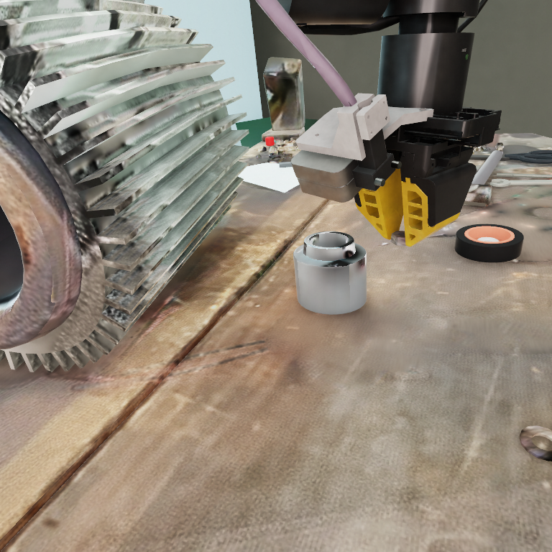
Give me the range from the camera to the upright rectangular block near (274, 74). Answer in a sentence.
The range from the camera to the upright rectangular block near (274, 74) is 1.066 m.
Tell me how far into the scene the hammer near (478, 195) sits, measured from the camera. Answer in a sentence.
The z-distance from the camera to the hammer near (478, 195) is 0.623 m.
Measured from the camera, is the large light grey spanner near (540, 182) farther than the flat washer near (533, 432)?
Yep.
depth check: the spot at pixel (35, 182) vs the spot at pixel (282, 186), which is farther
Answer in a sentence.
Of the two, the spot at pixel (35, 182) and the spot at pixel (282, 186), the farther is the spot at pixel (282, 186).
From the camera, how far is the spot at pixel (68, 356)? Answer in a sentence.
The spot at pixel (68, 356) lies at roughly 0.386 m from the camera.
